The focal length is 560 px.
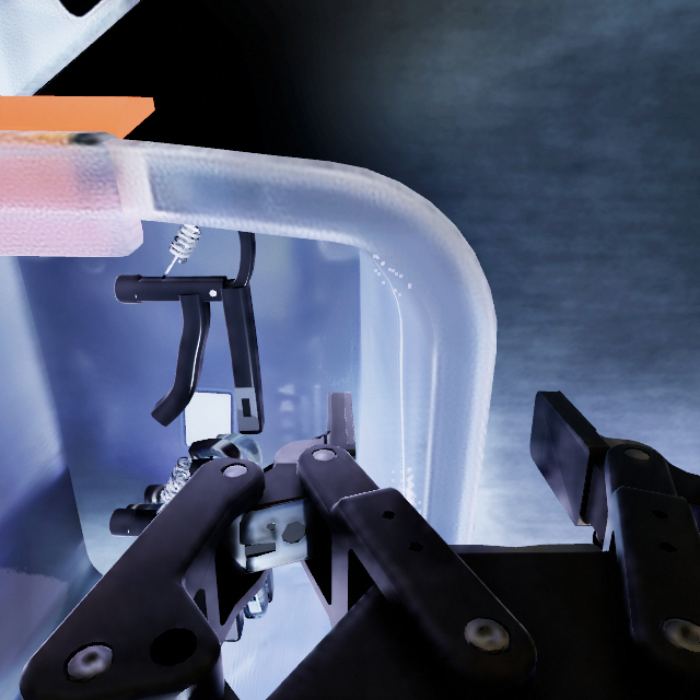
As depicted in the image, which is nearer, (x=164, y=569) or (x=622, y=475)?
(x=164, y=569)

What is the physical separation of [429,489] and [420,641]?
0.097 meters

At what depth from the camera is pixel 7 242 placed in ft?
0.444

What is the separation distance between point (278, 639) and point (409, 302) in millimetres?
354

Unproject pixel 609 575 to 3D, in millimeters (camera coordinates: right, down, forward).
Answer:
(41, 36, 90)

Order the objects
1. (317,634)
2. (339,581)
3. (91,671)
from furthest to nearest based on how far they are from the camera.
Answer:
(317,634), (339,581), (91,671)

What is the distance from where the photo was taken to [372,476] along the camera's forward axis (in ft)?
1.166

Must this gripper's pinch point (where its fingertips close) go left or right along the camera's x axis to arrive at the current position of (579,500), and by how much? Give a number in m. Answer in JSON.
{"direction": "right", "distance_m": 0.028}

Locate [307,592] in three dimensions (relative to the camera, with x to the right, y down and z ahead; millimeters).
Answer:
(-35, 200, 465)

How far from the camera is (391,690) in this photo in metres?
0.069

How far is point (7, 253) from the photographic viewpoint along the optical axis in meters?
0.137

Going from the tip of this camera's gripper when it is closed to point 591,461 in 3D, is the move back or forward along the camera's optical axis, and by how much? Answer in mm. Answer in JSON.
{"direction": "back", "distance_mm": 41}

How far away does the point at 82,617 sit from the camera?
0.252 ft

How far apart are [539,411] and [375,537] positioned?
91 mm

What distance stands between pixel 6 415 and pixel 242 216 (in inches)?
11.29

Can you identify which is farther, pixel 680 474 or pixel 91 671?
pixel 680 474

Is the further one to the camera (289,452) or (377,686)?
(289,452)

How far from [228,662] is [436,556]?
1.296ft

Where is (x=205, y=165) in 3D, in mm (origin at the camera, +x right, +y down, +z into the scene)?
(-33, -42, 129)

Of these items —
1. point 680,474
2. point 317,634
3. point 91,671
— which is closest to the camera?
point 91,671

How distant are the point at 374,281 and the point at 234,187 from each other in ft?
0.502

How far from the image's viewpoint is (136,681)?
2.66 inches

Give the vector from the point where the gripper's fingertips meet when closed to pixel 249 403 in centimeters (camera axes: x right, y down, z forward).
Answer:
(-9.3, 1.4, 19.7)

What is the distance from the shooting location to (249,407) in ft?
1.211

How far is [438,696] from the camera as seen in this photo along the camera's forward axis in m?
0.069

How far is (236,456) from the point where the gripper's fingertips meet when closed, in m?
0.231

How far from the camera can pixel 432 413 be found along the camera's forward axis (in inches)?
6.22
